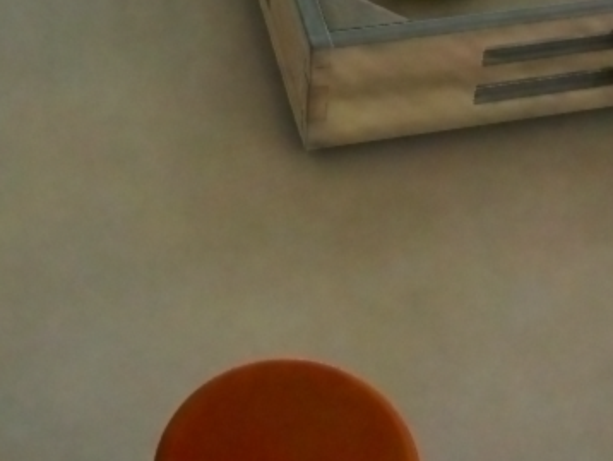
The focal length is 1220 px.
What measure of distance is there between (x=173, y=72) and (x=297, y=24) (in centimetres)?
7.0

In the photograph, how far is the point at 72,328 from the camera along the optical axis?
0.418 meters

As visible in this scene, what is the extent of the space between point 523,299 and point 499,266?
1.6 centimetres

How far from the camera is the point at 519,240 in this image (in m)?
0.449

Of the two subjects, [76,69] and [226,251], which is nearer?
[226,251]

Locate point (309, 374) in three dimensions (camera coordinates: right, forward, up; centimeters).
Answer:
(0.0, 18.8, -2.2)

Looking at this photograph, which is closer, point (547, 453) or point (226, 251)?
point (547, 453)

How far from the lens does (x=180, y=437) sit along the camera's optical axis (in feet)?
0.591

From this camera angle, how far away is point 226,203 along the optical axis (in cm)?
45.4

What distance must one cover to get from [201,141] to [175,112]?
0.018 m

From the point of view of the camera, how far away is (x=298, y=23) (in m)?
0.441

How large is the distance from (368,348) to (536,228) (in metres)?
0.084

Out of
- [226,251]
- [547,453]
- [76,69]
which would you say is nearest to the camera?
[547,453]

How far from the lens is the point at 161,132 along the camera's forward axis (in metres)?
0.473

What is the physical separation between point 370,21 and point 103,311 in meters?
0.139

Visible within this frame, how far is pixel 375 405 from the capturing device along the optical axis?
185mm

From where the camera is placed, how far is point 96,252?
1.436ft

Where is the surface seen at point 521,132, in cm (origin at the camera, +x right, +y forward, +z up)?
(8.5, 48.1, 3.9)

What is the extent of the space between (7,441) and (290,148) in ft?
0.508

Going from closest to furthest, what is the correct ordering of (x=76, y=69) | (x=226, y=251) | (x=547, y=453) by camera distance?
(x=547, y=453) → (x=226, y=251) → (x=76, y=69)

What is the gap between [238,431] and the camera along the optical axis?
0.595ft

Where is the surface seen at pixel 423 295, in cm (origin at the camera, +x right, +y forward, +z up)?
(4.2, 43.2, -2.3)
